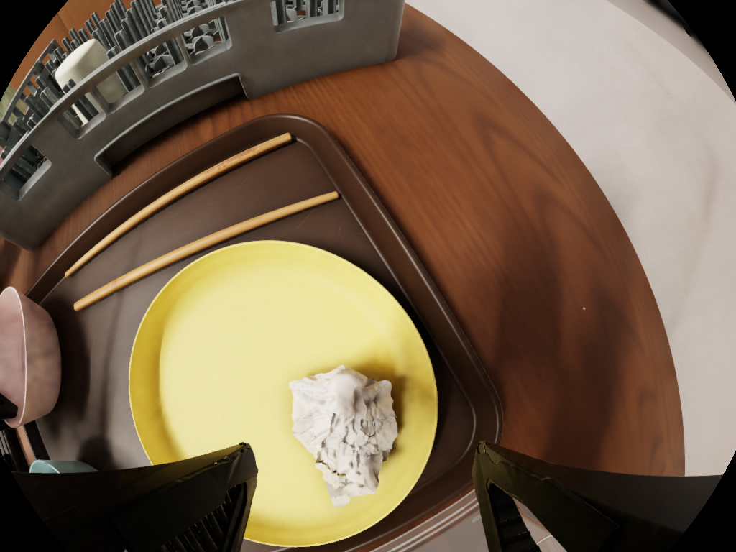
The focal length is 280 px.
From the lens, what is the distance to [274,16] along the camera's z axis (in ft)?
0.59

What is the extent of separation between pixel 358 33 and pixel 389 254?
211 millimetres

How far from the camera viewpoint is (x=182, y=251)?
159 millimetres

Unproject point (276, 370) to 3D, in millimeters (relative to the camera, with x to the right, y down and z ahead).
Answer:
(-54, 55, 152)

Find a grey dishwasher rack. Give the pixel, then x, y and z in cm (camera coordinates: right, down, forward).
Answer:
[248, 63], at (-9.9, -17.6, 17.2)

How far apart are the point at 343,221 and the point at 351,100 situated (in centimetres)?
12.6

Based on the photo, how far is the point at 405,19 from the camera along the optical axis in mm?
276

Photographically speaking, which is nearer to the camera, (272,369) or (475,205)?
(272,369)

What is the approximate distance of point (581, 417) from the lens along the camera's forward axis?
16.7 cm

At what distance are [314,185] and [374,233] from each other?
5.5 centimetres

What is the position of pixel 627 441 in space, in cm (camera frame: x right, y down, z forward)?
(26.7, 17.1, 16.2)

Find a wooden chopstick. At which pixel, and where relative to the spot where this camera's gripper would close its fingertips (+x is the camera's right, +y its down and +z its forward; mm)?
[274,142], offset (-67, -160, 113)

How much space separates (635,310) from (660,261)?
67 millimetres

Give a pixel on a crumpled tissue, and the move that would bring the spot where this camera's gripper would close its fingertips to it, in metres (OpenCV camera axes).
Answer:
(329,424), offset (-0.017, 0.014, 0.054)

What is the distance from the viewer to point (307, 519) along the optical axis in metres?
0.13

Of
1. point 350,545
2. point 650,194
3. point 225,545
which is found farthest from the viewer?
point 650,194

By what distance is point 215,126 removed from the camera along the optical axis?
199 millimetres

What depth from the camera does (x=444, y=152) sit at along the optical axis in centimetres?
21.1

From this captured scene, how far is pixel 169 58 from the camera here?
0.20 metres

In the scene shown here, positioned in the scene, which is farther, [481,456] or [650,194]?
[650,194]
